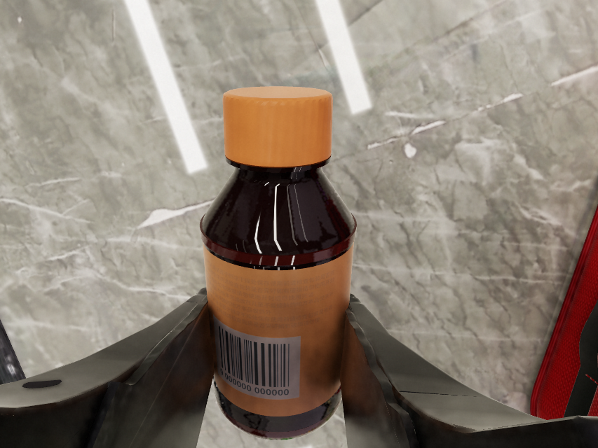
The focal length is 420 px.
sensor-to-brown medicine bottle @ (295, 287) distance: 10.4 centimetres.
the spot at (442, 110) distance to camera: 21.9 centimetres.
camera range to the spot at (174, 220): 23.3 centimetres.
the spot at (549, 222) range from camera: 22.5 centimetres.
